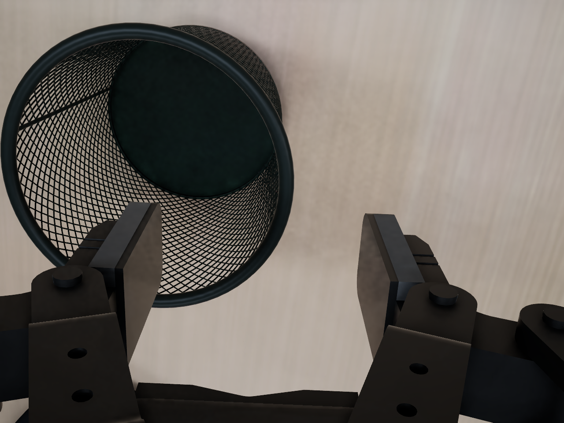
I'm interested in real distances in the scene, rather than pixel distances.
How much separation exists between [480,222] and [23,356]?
0.237m

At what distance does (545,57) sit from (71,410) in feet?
0.835

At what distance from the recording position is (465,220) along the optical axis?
0.302 m

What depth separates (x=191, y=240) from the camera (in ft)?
1.047

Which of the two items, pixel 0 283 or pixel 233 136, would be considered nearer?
pixel 233 136

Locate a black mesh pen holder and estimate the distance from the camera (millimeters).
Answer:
[181, 84], 288 millimeters

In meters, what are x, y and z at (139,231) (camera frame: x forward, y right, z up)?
(0.136, -0.030, -0.004)

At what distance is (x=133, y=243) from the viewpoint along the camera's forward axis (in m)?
0.130

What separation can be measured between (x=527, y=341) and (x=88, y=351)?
7.0 cm

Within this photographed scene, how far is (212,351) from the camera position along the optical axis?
34.2 cm

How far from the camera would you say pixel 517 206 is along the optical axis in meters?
0.297

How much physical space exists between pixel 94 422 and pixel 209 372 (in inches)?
11.12

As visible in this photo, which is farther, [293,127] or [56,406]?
[293,127]

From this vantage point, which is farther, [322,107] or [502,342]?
[322,107]

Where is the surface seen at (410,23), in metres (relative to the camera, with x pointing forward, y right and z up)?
(0.271, 0.054, 0.079)

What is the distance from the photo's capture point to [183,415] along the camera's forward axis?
0.083m

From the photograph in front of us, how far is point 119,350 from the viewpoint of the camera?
0.086 m

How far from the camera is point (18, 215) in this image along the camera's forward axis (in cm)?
20.9
